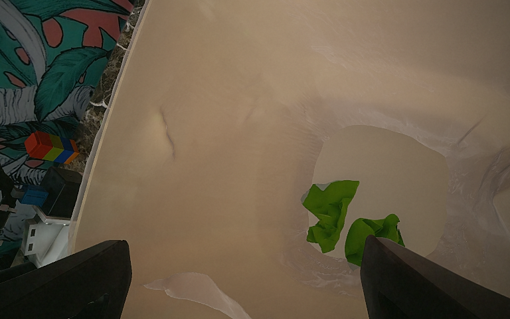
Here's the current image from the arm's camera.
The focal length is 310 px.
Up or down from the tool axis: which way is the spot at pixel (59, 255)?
For pointing at the spot at pixel (59, 255), the required vertical shift in gripper coordinates is down.
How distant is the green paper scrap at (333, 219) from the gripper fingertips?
Around 244 mm to the green paper scrap at (333, 219).
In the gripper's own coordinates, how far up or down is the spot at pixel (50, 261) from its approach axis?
Jog 108 mm down.
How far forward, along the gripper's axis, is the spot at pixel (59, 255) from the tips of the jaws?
About 133 mm, forward only.
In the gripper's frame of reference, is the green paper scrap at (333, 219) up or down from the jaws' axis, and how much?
The up/down offset of the green paper scrap at (333, 219) from the tool axis, in gripper coordinates, is 110 mm down.
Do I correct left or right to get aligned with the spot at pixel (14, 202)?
I'd say left.
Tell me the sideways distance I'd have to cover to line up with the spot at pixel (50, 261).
162 mm left, more or less.
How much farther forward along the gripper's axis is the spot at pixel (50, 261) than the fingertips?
Looks like 133 mm.
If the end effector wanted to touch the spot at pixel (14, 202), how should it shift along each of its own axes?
In the end effector's own frame, reaching the spot at pixel (14, 202) takes a move of 171 mm left, 50 mm down and 127 mm forward.
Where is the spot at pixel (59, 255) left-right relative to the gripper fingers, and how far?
My estimate is 153 mm left.
